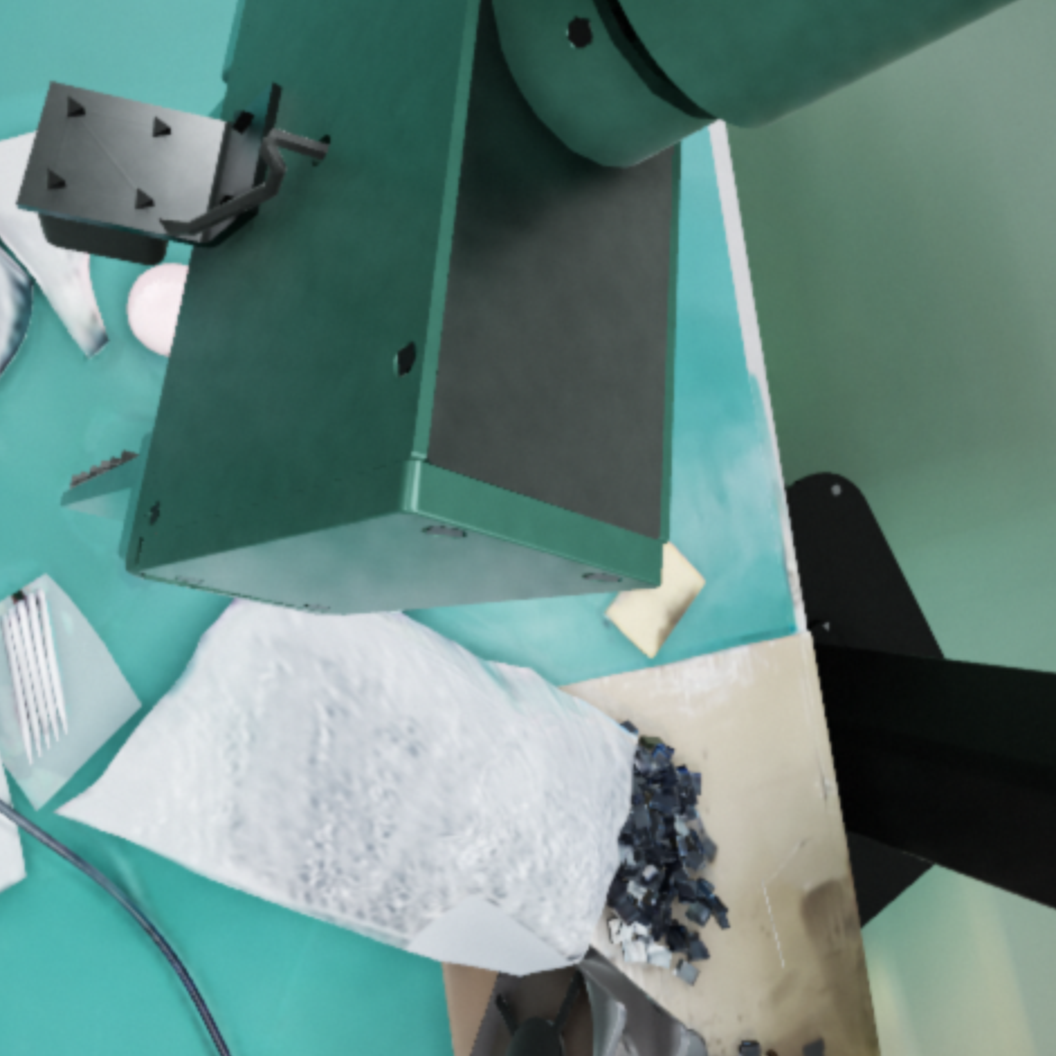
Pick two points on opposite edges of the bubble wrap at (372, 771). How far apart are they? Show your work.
True size ~ 25.2 cm
Edge pixels: (166, 693), (619, 865)
Size in pixels = sqrt((619 - 166)**2 + (865 - 693)**2) = 485 px
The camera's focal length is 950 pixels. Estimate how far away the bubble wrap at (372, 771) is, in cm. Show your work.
Distance from the camera = focal length * true size / size in pixels = 950 * 25.2 / 485 = 49.4 cm
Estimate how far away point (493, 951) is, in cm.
48.8
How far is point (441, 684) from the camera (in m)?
0.503
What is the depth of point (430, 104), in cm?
12.5
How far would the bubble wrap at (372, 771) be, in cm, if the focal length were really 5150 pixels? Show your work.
Distance from the camera = focal length * true size / size in pixels = 5150 * 25.2 / 485 = 267.6 cm
